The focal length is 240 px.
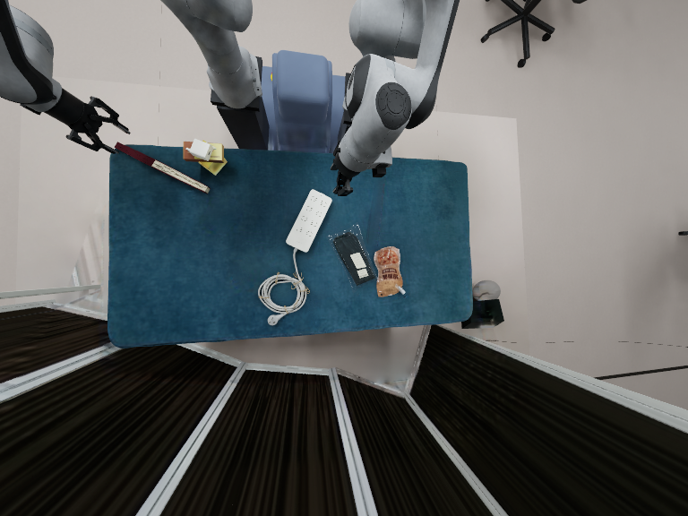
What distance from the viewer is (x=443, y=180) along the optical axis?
103.0 cm

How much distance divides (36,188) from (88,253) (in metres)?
0.46

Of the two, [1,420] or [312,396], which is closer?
[1,420]

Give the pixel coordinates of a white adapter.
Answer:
(200, 150)

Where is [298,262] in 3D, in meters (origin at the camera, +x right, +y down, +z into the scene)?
(-0.175, 0.016, 0.912)

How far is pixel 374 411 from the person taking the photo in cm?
122.4

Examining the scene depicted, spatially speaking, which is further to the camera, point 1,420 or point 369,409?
point 369,409

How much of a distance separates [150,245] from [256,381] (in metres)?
0.89

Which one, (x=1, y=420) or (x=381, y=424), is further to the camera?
(x=381, y=424)

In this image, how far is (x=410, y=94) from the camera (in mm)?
450

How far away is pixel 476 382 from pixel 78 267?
2250mm

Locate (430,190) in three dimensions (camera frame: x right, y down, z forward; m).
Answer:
(0.374, -0.292, 1.017)

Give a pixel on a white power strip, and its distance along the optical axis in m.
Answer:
[300, 235], 0.889 m

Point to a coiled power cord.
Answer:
(274, 320)

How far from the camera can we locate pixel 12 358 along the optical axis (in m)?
0.82

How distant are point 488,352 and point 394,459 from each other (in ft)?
2.05

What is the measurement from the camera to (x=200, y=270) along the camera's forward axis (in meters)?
0.85

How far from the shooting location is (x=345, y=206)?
952 millimetres

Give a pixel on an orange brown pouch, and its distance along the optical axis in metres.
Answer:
(390, 280), 0.950 metres

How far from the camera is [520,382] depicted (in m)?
0.93

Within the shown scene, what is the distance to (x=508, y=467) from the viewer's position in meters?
0.87
